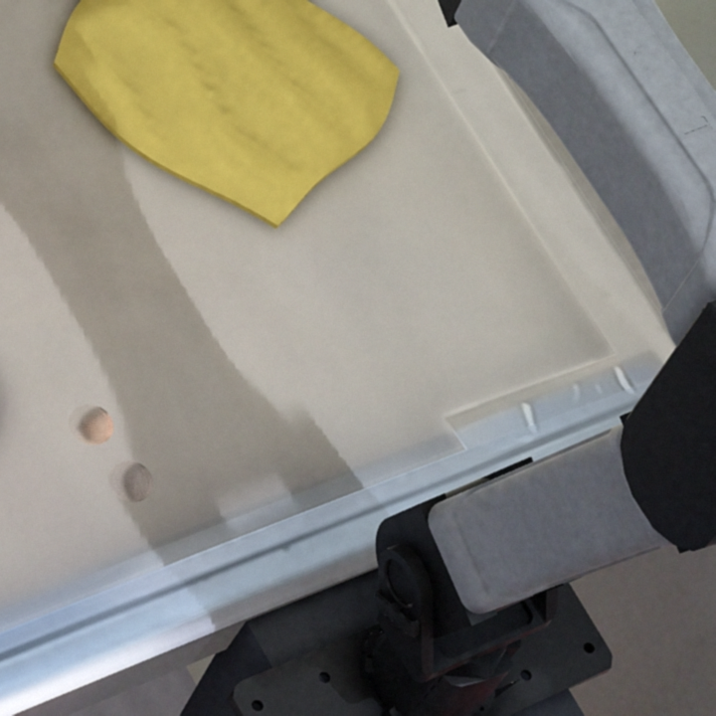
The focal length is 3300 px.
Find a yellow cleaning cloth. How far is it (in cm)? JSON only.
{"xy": [198, 80], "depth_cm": 180.4}
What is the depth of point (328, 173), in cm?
181.4
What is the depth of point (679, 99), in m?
1.320
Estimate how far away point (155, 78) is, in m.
1.800
